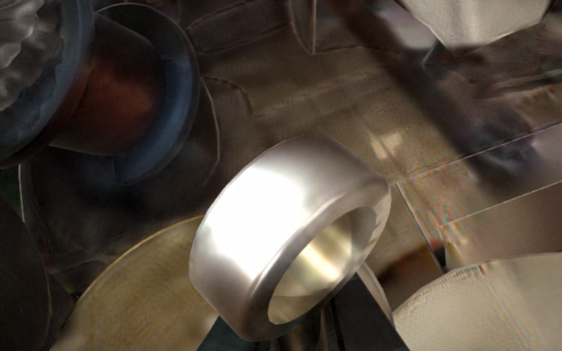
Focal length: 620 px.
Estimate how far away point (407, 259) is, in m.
0.426
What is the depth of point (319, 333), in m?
0.084
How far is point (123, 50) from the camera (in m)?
0.454
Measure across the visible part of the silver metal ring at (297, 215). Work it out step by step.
Actual size ~ 2.3 cm
Edge pixels: (233, 330), (339, 142)
Size in pixels = sqrt((339 - 233)**2 + (330 - 142)**2) = 216 px
